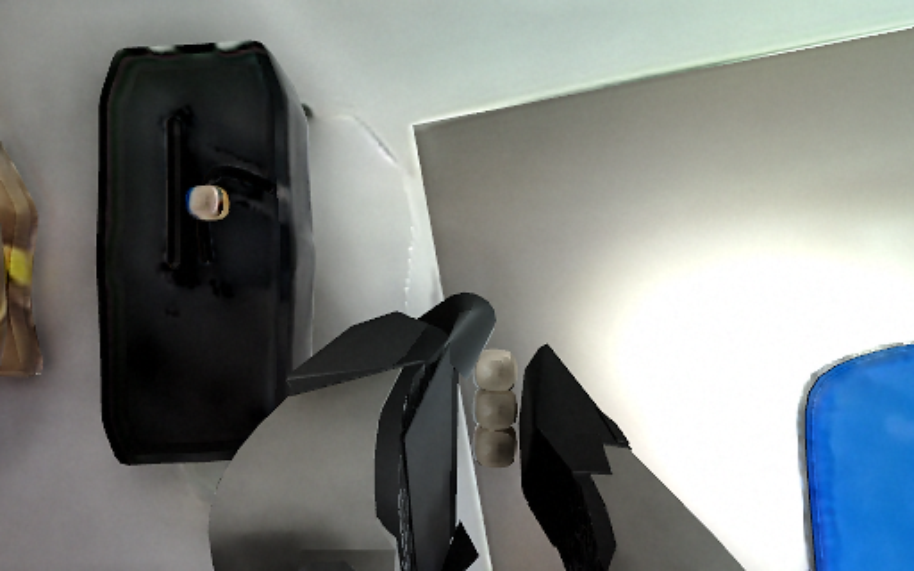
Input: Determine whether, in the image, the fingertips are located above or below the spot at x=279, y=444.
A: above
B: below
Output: A
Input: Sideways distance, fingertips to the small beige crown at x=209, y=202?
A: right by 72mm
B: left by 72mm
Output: B
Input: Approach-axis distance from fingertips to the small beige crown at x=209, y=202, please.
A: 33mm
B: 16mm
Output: A
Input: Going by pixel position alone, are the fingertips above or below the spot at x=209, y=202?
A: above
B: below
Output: B
